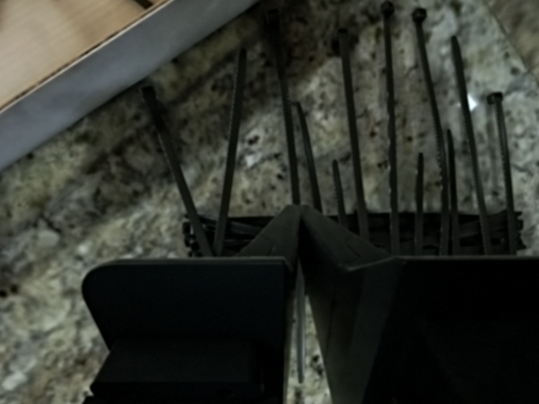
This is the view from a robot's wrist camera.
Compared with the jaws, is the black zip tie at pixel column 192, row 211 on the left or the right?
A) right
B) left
B)
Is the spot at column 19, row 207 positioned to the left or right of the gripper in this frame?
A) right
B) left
B)
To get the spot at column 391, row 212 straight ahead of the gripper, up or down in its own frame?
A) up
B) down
B)
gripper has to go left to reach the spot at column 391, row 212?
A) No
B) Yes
A)
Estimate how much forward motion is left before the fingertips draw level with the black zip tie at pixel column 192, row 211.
0.8 in.
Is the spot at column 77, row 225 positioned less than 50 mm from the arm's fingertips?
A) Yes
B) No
B)
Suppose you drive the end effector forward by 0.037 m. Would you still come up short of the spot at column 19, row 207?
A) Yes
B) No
B)
